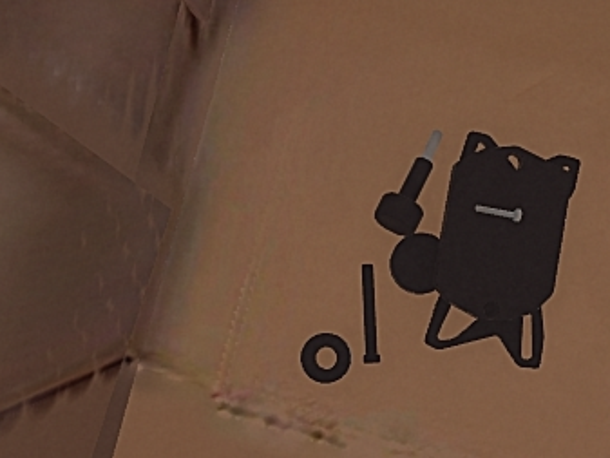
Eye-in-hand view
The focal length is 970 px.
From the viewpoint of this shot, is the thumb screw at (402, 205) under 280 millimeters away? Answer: no
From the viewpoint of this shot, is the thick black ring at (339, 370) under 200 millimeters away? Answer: no
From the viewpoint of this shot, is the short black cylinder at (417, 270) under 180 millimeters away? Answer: no
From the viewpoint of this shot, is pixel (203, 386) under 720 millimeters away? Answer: yes
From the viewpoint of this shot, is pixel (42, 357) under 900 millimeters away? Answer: yes
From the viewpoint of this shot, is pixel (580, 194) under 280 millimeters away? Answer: no
